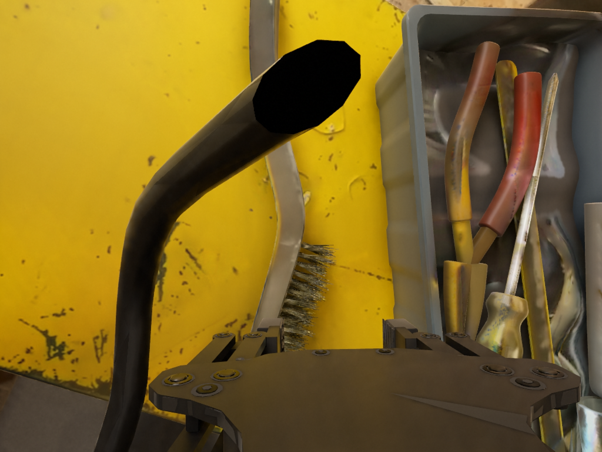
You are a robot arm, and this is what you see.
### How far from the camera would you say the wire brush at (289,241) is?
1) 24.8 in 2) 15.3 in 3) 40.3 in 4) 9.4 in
4) 9.4 in

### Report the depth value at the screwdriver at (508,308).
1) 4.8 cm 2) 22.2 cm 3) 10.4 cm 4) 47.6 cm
2) 22.2 cm

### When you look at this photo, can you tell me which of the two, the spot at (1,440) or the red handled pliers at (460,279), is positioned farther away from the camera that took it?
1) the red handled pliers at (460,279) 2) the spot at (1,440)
2) the spot at (1,440)

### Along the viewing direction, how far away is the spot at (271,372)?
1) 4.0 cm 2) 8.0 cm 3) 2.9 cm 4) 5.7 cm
2) 8.0 cm

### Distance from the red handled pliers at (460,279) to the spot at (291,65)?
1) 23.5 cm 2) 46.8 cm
1) 23.5 cm

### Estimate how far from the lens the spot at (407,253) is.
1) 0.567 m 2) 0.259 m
2) 0.259 m

